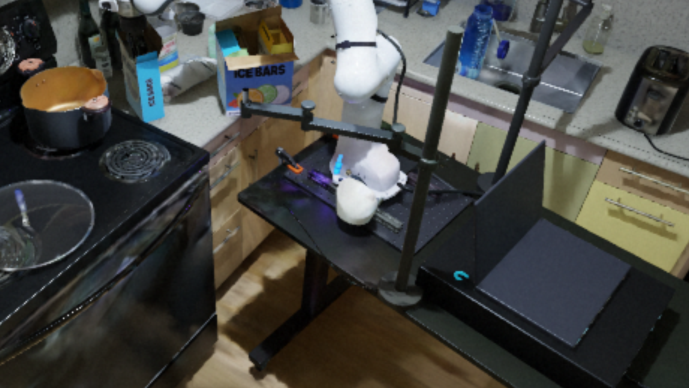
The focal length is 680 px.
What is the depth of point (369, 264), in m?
1.74
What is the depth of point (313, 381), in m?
2.36
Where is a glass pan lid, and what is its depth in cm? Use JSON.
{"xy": [41, 237], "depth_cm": 152.9}
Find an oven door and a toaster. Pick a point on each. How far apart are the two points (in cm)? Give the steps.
Oven door: pixel (162, 264), depth ≈ 185.9 cm
Toaster: pixel (674, 78), depth ≈ 196.0 cm
Offset in the image plane ≈ 155.7 cm
Depth offset = 196.0 - 185.9 = 10.1 cm
Straight-line distance = √(offset in the image plane² + depth offset²) = √(155.7² + 10.1²) = 156.0 cm
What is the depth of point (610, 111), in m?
2.17
